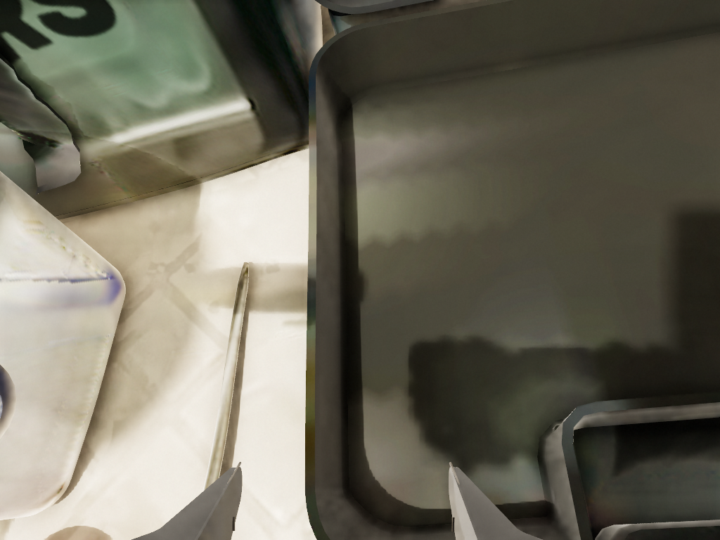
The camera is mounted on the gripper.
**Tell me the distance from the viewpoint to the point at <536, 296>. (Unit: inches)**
9.6

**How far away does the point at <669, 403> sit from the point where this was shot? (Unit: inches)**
7.0

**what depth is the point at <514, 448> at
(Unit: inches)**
8.6

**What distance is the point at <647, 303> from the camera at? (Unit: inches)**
9.2

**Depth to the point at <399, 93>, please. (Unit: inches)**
12.0

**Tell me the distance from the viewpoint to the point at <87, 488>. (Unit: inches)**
9.8

